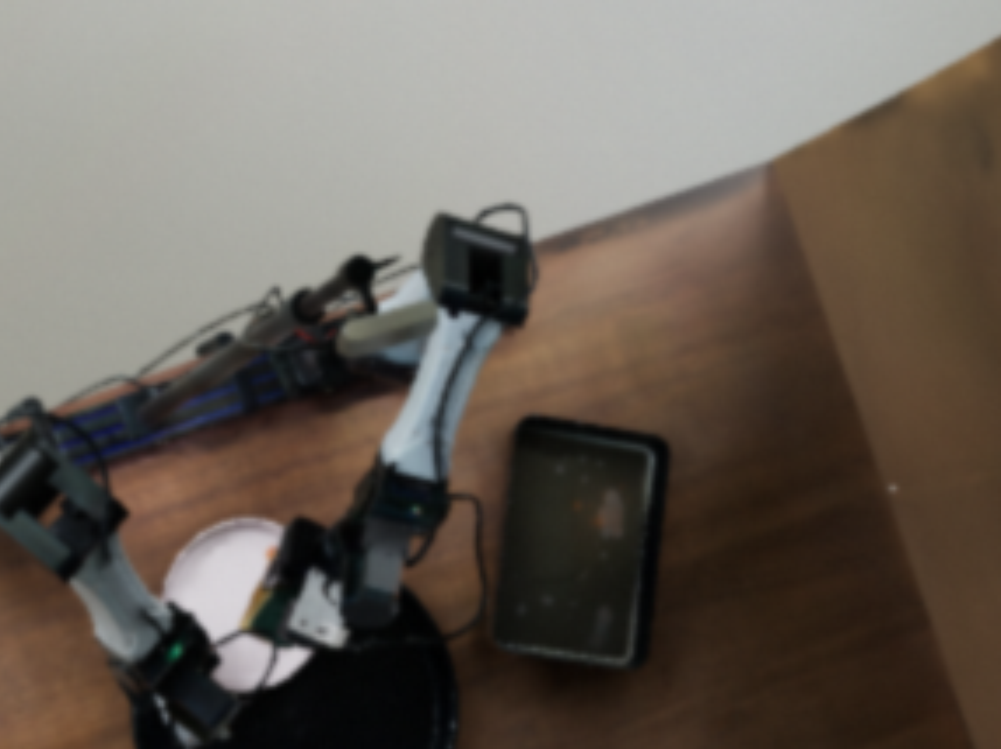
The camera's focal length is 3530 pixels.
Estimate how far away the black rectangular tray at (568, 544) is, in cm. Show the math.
Physical size ≈ 26.6 cm
Edges: (565, 661), (592, 423)
Size in the image = √((592 - 565)² + (661 - 423)²) = 240 px
Distance = focal length × physical size / size in the image = 3530 × 26.6 / 240 = 391.2 cm
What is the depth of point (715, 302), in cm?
401.7
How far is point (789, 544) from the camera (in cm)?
403.7
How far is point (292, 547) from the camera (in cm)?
360.9
